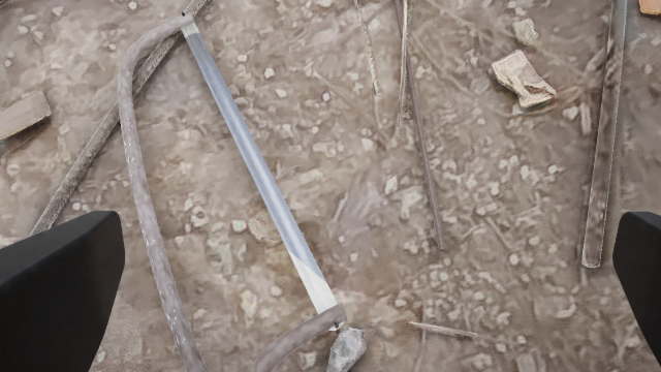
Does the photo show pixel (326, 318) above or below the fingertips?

Pixel (326, 318) appears below the fingertips in the photo.

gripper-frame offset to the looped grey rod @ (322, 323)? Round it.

Move 1 centimetre to the left, 16 centimetres down and 19 centimetres forward.

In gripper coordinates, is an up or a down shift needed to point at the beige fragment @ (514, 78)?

For pointing at the beige fragment @ (514, 78), the required vertical shift in the gripper frame is down.

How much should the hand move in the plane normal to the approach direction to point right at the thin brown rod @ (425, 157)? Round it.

To line the gripper up with the thin brown rod @ (425, 157) in its own frame, it should move 7 centimetres to the right and 12 centimetres down.

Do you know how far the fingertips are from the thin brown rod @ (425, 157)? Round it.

Approximately 38 centimetres.

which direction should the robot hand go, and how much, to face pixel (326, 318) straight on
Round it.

About 1 centimetre to the left and 16 centimetres down.

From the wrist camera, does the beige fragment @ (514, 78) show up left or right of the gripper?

Right, that's it.

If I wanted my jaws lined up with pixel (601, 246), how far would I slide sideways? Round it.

It's 18 centimetres to the right.

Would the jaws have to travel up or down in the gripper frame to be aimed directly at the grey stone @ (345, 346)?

For pointing at the grey stone @ (345, 346), the required vertical shift in the end effector's frame is down.

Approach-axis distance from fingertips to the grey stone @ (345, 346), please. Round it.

Estimated 24 centimetres.

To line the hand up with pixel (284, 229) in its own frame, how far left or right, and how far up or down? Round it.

Aligning the claw with pixel (284, 229) in the gripper's own frame takes 3 centimetres to the left and 13 centimetres down.

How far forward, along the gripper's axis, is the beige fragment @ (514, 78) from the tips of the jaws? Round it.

It's 41 centimetres.

